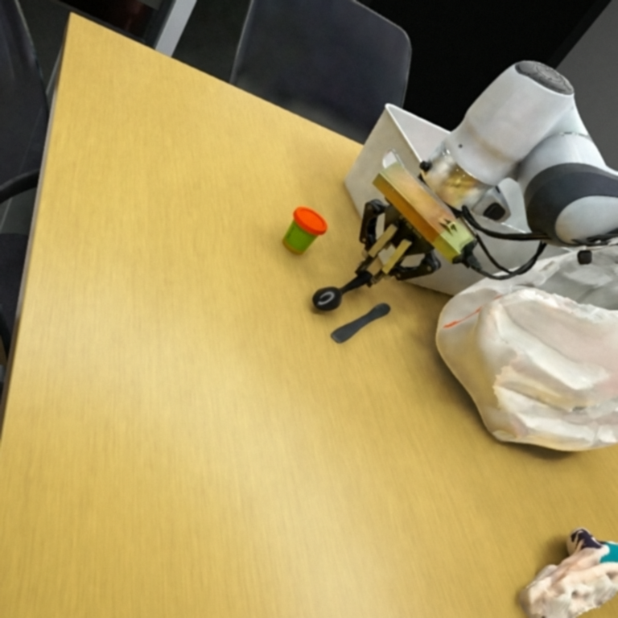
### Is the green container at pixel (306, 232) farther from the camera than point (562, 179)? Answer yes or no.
Yes.

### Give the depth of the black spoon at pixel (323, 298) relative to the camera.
84.8 centimeters.

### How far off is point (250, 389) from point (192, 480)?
14.1 centimeters.

